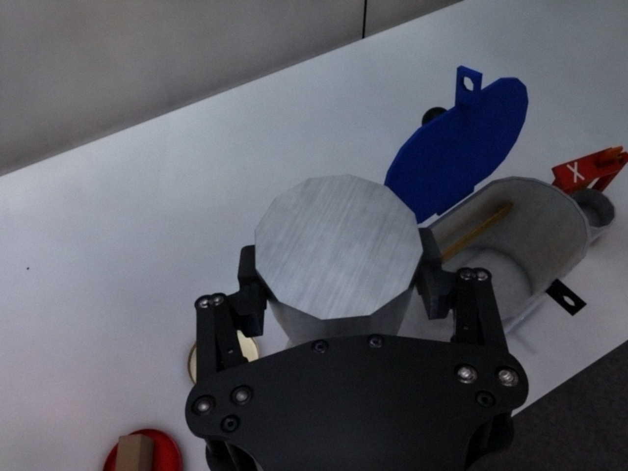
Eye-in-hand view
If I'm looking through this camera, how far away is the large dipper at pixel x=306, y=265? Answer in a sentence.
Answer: It's roughly 16 cm from the lens.
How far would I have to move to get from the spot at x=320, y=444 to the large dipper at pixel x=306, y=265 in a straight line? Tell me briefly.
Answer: About 6 cm.
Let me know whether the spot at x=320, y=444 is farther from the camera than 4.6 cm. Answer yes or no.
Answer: yes
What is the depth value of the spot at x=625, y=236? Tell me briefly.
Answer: Depth: 48 cm.
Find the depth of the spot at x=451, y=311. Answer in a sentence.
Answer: That's 32 cm.
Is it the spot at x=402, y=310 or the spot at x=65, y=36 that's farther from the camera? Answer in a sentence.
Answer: The spot at x=65, y=36 is the more distant one.
